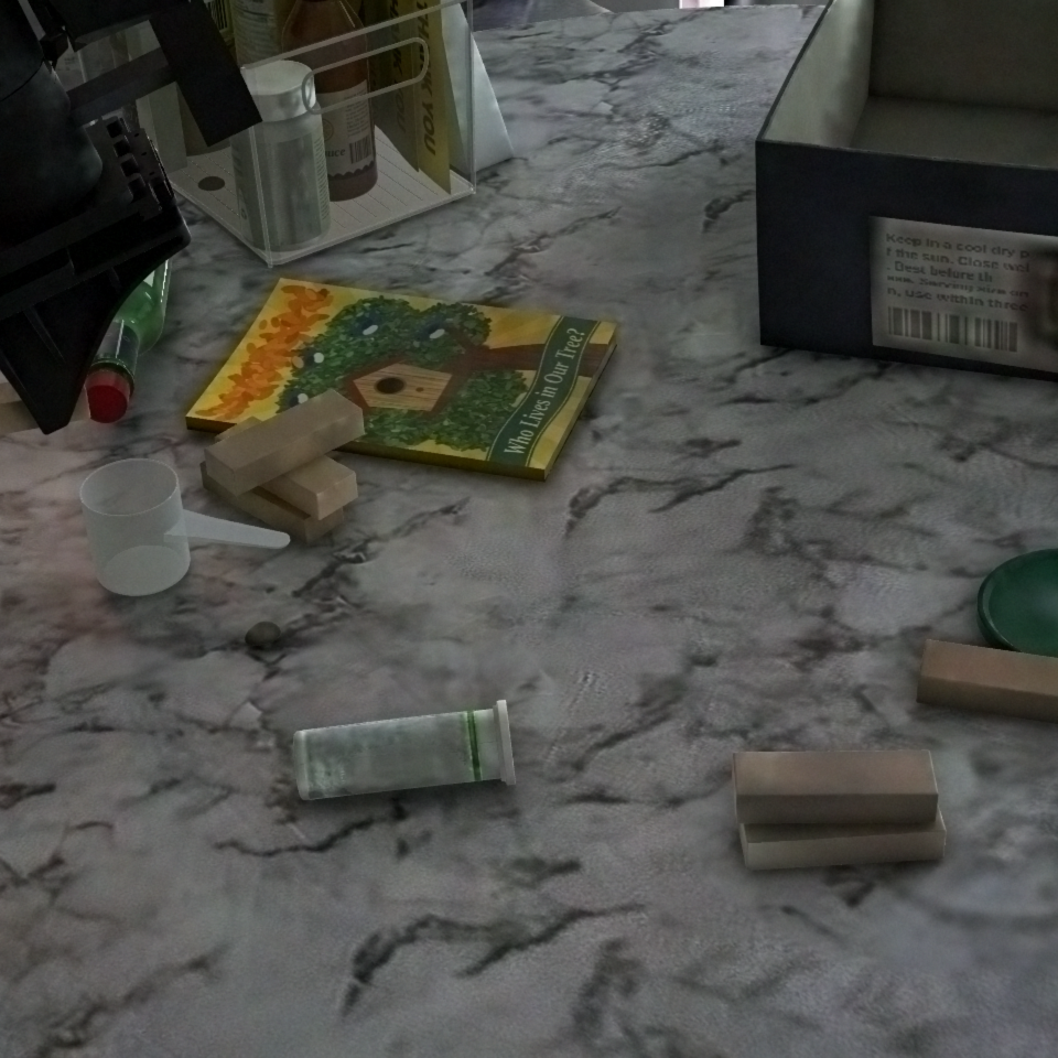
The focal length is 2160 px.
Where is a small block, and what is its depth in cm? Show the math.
Location: (991, 679)
Opposite edges: (994, 714), (1003, 650)
Size in pixels = sqrt((1003 - 994)**2 + (714 - 650)**2) = 65 px
Real size ~ 2.8 cm
Depth = focal length * real size / size in pixels = 2160 * 2.8 / 65 = 93.0 cm
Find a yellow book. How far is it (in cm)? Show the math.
Location: (524, 378)
Opposite edges: (234, 351), (586, 403)
Size in pixels = sqrt((586 - 234)**2 + (403 - 351)**2) = 356 px
Real size ~ 19.3 cm
Depth = focal length * real size / size in pixels = 2160 * 19.3 / 356 = 117.1 cm
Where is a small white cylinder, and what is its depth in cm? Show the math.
Location: (316, 767)
Opposite edges: (294, 765), (496, 743)
Size in pixels = sqrt((496 - 294)**2 + (765 - 743)**2) = 203 px
Real size ~ 8.1 cm
Depth = focal length * real size / size in pixels = 2160 * 8.1 / 203 = 86.2 cm
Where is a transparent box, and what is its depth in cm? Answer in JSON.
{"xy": [429, 123], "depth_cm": 124.1}
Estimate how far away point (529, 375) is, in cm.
110.5
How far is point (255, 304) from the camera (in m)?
1.205
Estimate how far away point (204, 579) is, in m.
1.005
